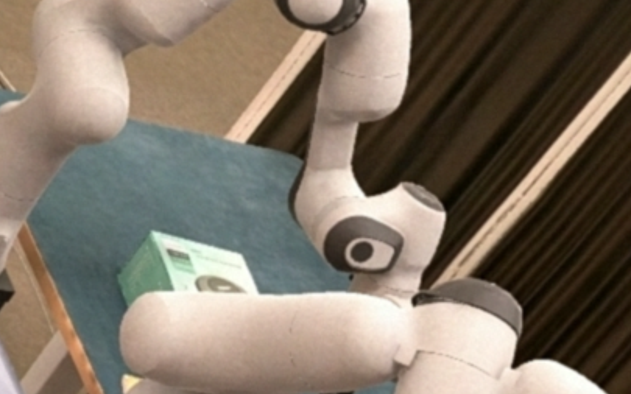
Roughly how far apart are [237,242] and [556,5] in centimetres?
75.2

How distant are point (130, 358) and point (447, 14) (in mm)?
1655

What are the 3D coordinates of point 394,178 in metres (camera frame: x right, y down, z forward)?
(0.144, -0.034, 4.122)

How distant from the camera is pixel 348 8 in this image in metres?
2.807

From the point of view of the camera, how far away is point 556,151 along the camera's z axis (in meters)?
3.839

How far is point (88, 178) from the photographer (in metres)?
3.428

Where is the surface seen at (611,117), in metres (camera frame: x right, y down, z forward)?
(0.493, -0.132, 3.781)

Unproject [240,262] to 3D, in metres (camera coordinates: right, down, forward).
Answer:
(-0.109, 0.095, 3.305)

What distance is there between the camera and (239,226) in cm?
358.2

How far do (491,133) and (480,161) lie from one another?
0.174ft

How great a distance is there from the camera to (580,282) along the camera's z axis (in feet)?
12.391

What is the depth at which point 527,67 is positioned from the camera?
12.868 feet

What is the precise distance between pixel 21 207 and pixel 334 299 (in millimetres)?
703

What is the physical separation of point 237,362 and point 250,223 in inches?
43.75

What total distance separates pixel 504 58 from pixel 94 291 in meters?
1.060

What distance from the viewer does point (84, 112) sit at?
282.2 centimetres

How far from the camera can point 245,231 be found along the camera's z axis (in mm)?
3582

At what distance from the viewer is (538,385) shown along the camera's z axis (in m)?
2.373
